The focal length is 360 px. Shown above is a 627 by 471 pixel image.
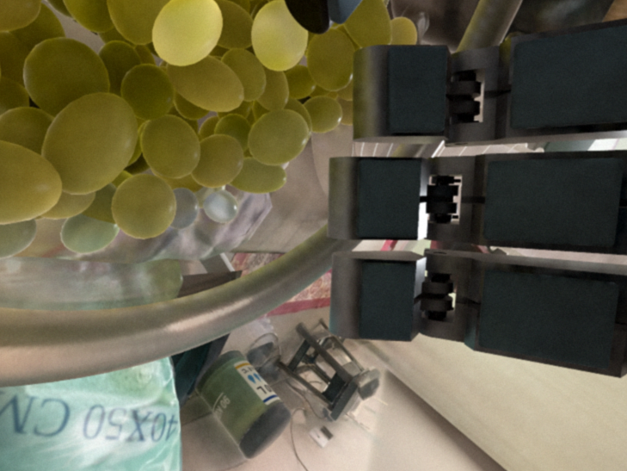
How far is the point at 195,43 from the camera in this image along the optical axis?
0.092 metres

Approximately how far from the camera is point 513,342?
0.100m

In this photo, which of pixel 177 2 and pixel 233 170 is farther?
pixel 233 170

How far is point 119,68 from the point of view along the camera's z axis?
10.9 centimetres

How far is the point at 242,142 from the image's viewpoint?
0.139 metres

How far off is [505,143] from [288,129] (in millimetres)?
73

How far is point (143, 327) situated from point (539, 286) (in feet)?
0.368

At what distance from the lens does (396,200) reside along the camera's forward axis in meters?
0.105

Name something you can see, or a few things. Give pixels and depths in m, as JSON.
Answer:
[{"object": "loose grape", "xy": [78, 141], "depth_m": 0.086}, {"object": "green cylindrical container", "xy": [227, 391], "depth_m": 1.761}, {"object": "green grape", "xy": [280, 32], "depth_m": 0.114}]

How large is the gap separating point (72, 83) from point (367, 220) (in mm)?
86

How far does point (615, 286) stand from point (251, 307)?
111mm

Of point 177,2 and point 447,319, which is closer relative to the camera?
point 177,2

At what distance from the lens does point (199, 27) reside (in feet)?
0.303

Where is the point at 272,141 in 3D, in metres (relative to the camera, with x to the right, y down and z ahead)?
(-0.015, -0.034, 0.132)

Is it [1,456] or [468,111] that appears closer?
[468,111]

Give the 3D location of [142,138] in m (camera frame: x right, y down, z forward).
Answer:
(-0.052, -0.029, 0.109)

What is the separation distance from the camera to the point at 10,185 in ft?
0.230

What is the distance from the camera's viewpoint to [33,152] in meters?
0.078
